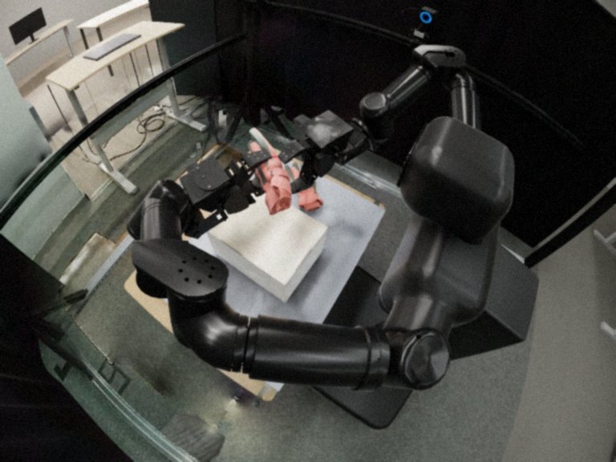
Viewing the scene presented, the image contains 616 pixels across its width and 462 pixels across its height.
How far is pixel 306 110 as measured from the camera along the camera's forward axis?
5.869ft

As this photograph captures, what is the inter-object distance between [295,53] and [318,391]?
1787mm

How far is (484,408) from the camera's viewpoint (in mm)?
1172

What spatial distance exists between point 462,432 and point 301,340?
1539mm

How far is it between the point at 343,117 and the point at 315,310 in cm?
133.6

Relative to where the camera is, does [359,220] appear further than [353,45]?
No

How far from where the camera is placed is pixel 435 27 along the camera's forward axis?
97.3 centimetres

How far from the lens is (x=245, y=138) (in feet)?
6.666

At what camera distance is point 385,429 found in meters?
1.122

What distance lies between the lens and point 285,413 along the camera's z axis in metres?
1.138

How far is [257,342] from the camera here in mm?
291

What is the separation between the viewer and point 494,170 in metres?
0.286

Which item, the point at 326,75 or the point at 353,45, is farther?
the point at 326,75

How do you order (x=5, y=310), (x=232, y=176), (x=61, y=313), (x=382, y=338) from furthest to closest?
(x=61, y=313), (x=5, y=310), (x=232, y=176), (x=382, y=338)

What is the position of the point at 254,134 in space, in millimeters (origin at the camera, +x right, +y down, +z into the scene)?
(-120, -217, 595)

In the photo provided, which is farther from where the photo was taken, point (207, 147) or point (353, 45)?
point (207, 147)

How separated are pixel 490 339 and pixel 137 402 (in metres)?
1.518

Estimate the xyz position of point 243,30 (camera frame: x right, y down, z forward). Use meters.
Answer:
(-0.428, -1.330, 1.488)

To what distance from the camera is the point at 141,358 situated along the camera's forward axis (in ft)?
3.845

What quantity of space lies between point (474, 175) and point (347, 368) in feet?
0.902

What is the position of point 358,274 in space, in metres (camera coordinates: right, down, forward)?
(0.233, 0.203, 1.275)

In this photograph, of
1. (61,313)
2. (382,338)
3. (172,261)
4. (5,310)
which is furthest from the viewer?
(61,313)

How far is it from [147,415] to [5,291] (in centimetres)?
95.6
